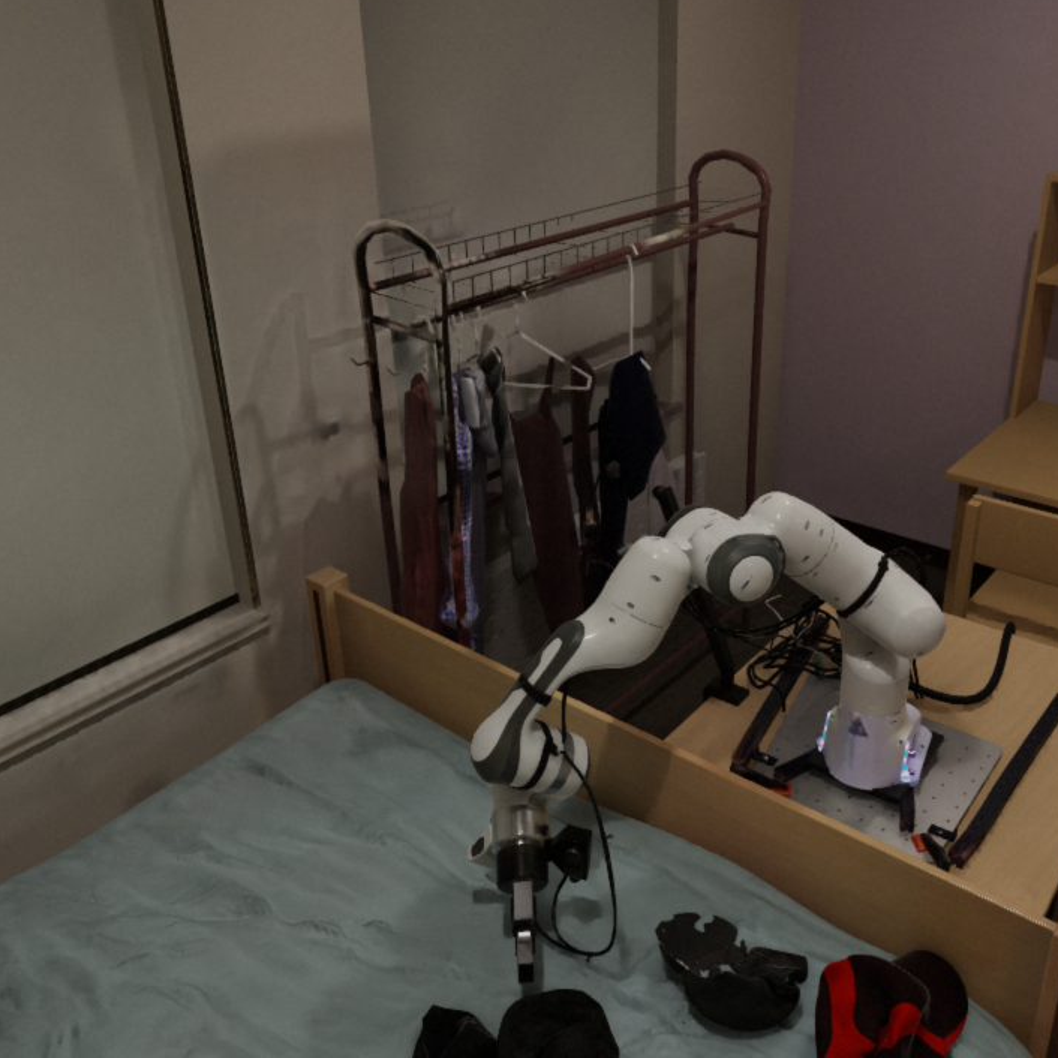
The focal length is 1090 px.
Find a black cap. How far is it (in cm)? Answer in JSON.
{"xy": [751, 1000], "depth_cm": 145.1}
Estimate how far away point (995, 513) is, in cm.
293.8
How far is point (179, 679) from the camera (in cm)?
246.2
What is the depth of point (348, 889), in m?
1.734
